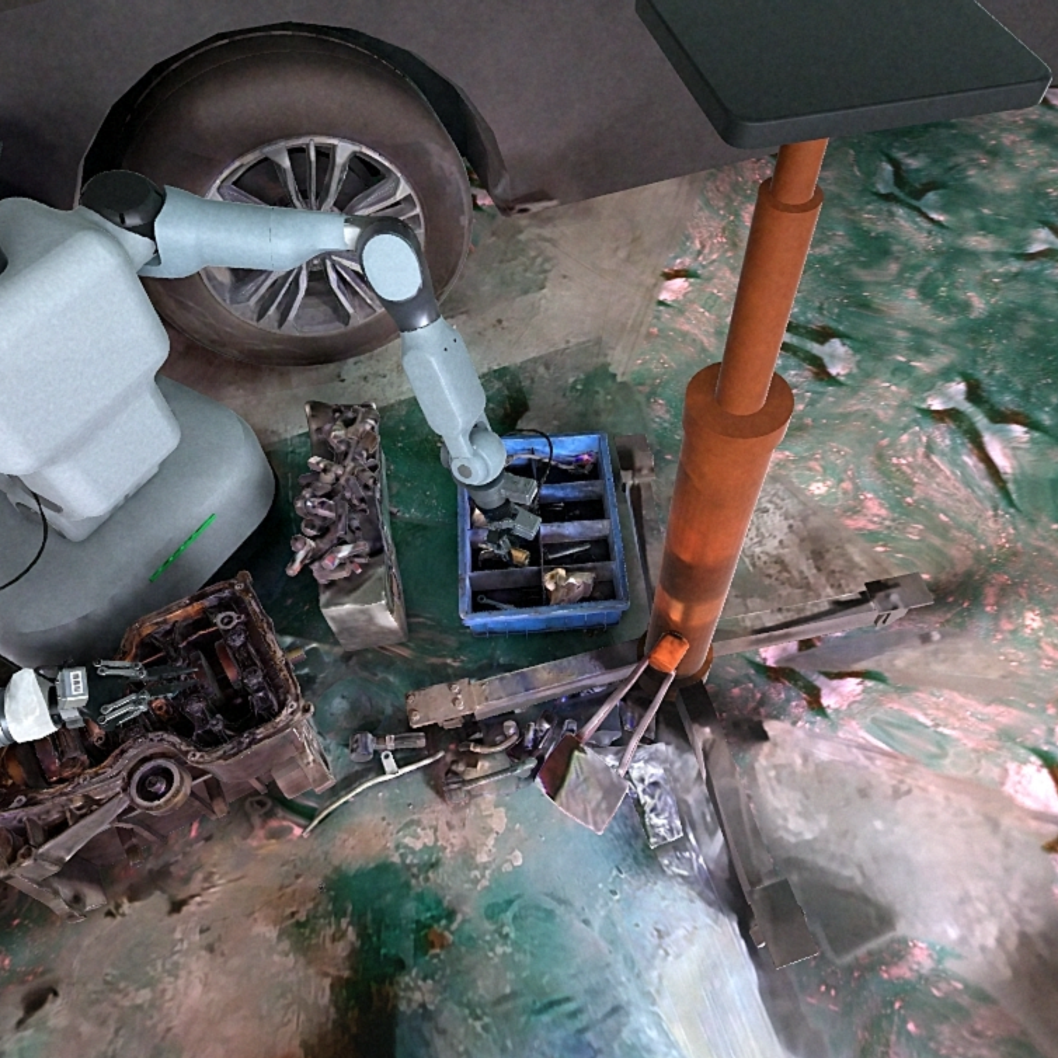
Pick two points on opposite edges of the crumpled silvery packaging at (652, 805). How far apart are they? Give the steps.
Actual size ≈ 17.6 cm
Edge pixels: (641, 745), (660, 844)
Size in pixels = √((660 − 641)² + (844 − 745)²) = 101 px
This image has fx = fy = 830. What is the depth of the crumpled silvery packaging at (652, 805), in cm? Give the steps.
Distance from the camera = focal length × actual size / size in pixels = 830 × 17.6 / 101 = 144.6 cm
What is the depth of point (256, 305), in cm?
182.5
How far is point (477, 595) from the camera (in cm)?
168.0
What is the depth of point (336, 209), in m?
1.747
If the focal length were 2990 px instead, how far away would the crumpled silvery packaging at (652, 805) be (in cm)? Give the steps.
Distance from the camera = focal length × actual size / size in pixels = 2990 × 17.6 / 101 = 521.0 cm
